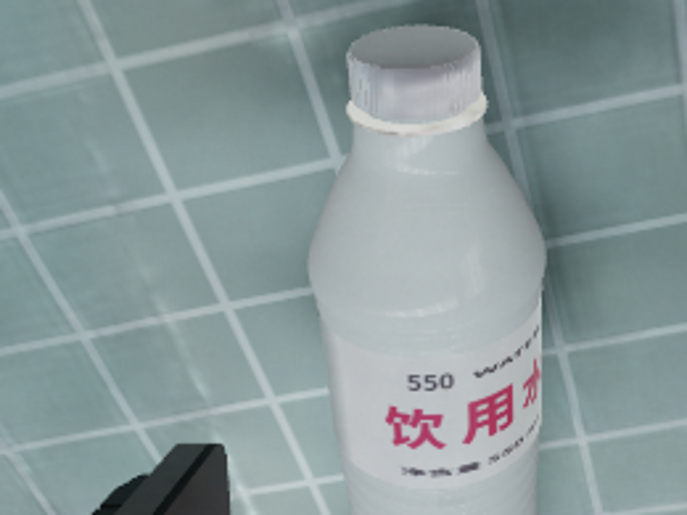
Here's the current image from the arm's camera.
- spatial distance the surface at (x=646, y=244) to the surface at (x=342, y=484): 14 cm
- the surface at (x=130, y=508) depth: 12 cm
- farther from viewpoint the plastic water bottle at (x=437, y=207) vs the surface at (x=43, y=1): The surface at (x=43, y=1)
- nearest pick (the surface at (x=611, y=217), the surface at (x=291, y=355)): The surface at (x=611, y=217)
